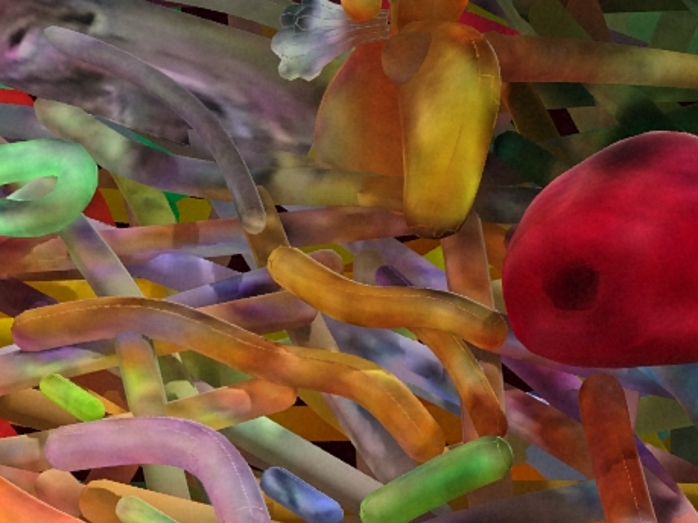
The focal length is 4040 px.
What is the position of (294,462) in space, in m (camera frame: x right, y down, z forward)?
(-0.008, 0.028, 0.567)

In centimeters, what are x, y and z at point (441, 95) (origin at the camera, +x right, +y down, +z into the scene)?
(1.3, -2.3, 56.4)

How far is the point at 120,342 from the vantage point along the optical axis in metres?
0.563

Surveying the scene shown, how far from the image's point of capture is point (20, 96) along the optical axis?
2.287 feet

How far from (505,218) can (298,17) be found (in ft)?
0.140

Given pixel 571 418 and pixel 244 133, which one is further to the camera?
pixel 244 133

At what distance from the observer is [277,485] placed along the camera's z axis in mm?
510

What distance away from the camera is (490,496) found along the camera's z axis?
548mm

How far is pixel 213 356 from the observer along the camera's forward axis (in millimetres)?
557

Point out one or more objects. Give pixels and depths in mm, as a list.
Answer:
- red bud (668, 280): 505 mm
- yellow orange flower (423, 119): 565 mm

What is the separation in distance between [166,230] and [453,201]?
66 millimetres

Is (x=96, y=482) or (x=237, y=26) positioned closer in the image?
(x=96, y=482)

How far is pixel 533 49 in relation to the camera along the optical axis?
0.586 m

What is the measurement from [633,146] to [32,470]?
0.098m

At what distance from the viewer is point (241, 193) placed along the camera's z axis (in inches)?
22.76

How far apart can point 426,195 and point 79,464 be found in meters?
0.068

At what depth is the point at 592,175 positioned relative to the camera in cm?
51.2
